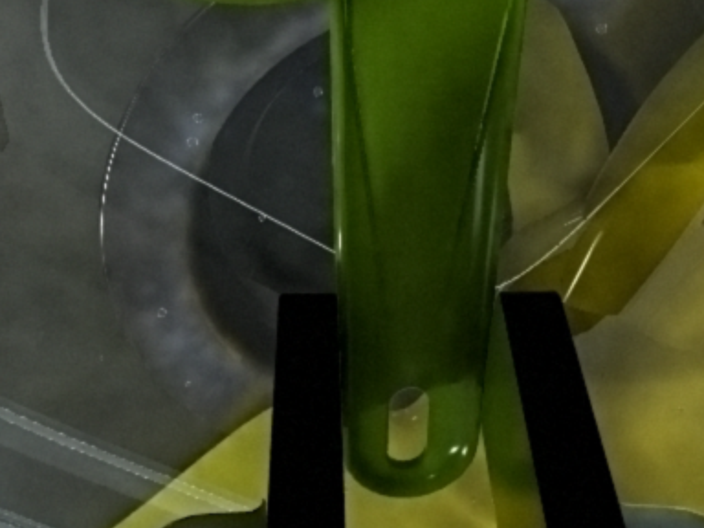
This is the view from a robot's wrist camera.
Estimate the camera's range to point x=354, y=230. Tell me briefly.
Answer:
Point x=354, y=230 sits 0.094 m from the camera.
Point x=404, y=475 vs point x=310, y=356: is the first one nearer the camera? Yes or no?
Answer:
no
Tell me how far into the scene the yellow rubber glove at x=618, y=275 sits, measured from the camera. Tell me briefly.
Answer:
The distance from the camera to the yellow rubber glove at x=618, y=275 is 0.145 m.
